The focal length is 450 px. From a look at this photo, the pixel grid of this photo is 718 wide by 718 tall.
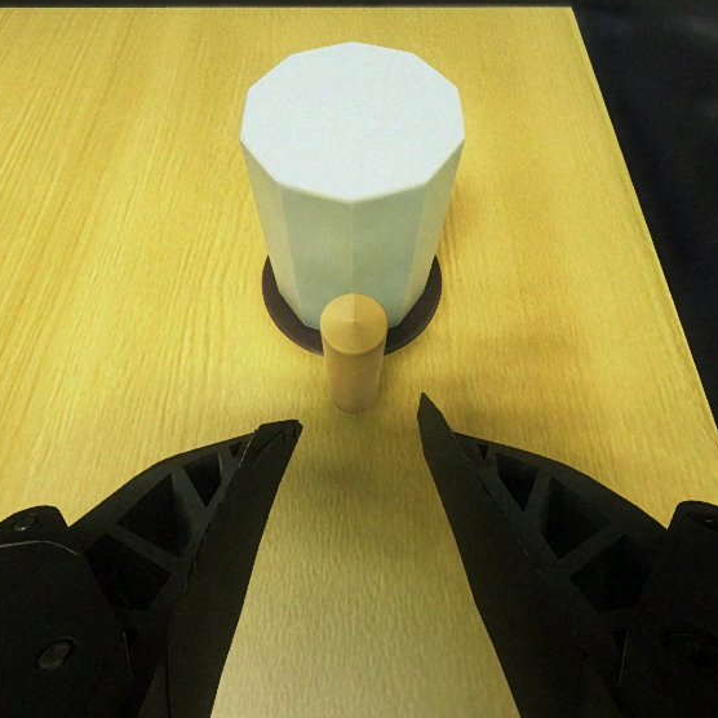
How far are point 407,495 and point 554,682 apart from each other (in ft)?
0.498

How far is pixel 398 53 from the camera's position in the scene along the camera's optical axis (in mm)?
164

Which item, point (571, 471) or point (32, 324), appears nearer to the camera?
point (571, 471)

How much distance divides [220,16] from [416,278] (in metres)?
0.315

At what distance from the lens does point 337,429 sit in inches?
8.58

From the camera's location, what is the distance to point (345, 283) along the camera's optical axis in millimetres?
182

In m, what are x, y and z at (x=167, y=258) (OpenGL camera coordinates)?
(-0.112, 0.059, -0.253)

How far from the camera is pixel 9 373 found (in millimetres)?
225

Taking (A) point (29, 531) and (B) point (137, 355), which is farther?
(B) point (137, 355)

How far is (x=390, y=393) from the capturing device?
8.87 inches

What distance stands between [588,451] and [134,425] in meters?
0.217

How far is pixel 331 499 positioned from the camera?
0.206m

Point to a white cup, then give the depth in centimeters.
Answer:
(332,153), 14.4 centimeters

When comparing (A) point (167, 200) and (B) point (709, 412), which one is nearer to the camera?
(B) point (709, 412)

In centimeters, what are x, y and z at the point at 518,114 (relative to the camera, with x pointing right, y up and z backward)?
(11.1, 17.1, -30.3)

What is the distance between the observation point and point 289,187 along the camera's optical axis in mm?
139

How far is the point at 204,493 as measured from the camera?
0.092m

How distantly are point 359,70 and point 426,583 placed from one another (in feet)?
0.677
